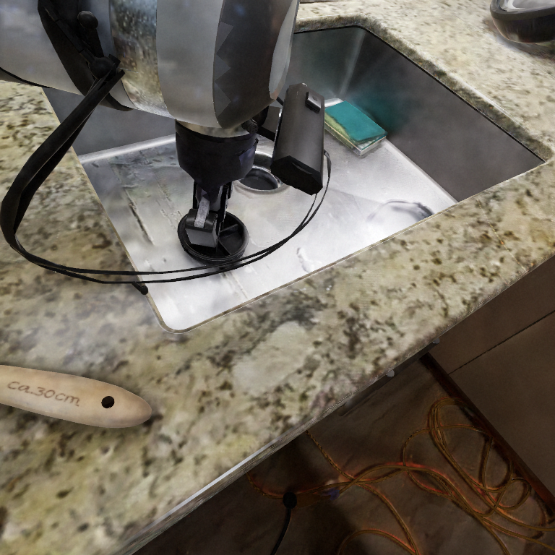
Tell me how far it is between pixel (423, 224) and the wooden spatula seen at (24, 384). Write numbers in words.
Three hundred twenty-five millimetres.
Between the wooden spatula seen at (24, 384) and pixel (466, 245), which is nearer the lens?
The wooden spatula seen at (24, 384).
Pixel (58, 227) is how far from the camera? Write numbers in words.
Two hundred seventy millimetres.
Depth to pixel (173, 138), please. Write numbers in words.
Five hundred eighty-one millimetres.
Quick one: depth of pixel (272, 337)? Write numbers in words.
Two hundred forty-nine millimetres.
